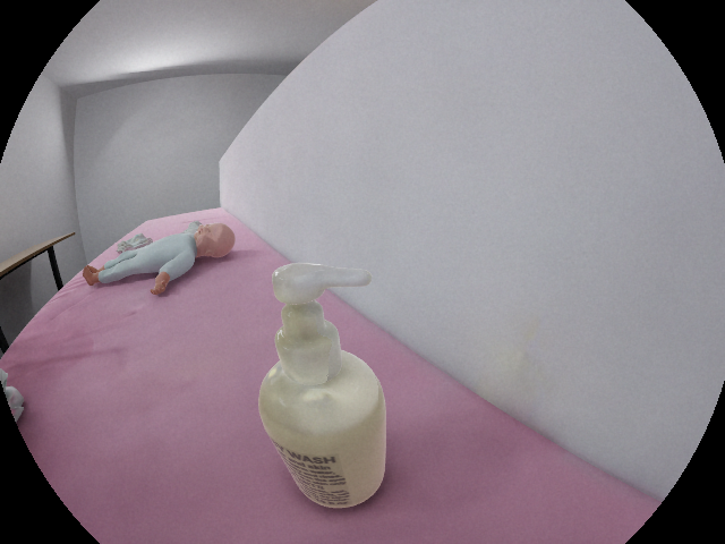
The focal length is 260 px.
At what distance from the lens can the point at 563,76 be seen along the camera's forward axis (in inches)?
4.52

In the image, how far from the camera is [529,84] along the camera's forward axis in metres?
0.141

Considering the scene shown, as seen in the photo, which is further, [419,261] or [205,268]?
[205,268]

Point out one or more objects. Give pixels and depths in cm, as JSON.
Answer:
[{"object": "cream pump bottle", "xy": [343, 418], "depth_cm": 10.3}, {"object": "baby doll", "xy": [173, 261], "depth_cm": 53.0}]

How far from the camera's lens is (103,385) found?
0.652 ft

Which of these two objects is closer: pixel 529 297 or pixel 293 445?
pixel 293 445

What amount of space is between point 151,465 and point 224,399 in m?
0.114

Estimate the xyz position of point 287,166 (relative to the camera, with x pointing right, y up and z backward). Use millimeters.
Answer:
(-186, 262, -591)

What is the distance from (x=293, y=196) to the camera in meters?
0.579

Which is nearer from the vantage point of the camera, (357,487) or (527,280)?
(357,487)

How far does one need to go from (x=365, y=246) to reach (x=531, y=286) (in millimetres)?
242

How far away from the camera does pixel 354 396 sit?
112 millimetres

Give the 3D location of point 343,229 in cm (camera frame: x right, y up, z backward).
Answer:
(-3.1, 6.9, -42.1)

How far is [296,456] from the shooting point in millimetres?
103

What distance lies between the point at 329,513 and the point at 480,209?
279 millimetres

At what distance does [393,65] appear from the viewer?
251 millimetres

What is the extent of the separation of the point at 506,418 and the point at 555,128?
0.265 meters

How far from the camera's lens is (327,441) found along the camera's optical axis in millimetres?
99
